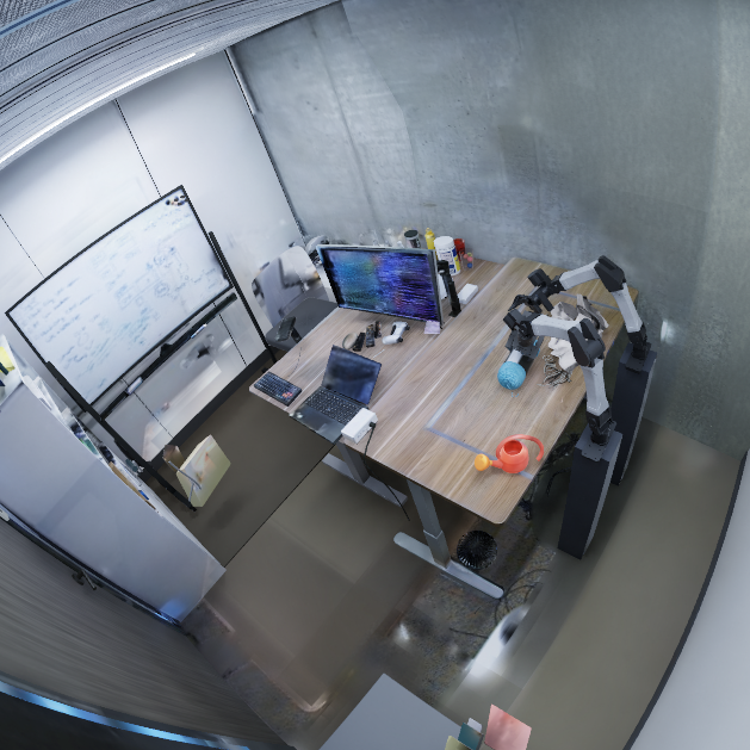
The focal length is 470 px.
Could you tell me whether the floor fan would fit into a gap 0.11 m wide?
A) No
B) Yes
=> A
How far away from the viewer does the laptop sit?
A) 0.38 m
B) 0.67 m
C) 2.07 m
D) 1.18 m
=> C
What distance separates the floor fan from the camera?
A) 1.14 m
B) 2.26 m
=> B
